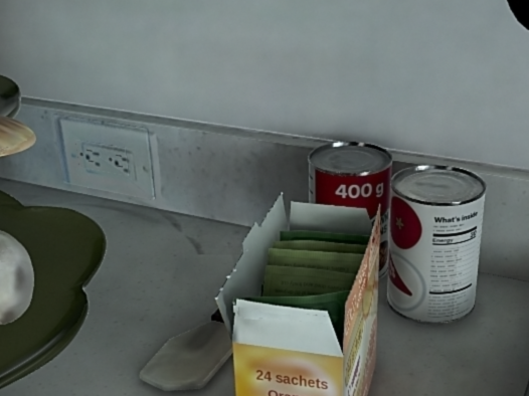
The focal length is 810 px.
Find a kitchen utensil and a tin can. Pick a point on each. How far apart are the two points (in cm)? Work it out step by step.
Kitchen utensil: at (185, 371), depth ~ 61.2 cm
Tin can: at (431, 233), depth ~ 63.3 cm
Difference across the image ~ 21.7 cm
Depth difference = 63.3 - 61.2 = 2.1 cm
Total distance = sqrt(difference across the image**2 + depth difference**2) = sqrt(21.7**2 + 2.1**2) = 21.8 cm
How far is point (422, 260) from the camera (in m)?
0.646
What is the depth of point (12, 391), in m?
0.605
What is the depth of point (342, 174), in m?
0.679
